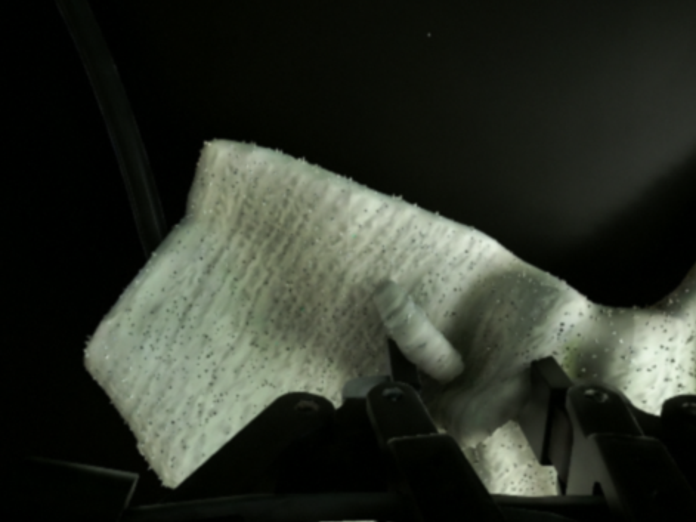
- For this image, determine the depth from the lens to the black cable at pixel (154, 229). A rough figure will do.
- 17cm
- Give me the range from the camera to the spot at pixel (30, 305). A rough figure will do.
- 21cm
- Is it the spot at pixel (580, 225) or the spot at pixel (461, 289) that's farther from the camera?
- the spot at pixel (580, 225)
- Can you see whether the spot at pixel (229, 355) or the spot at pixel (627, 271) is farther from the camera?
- the spot at pixel (627, 271)
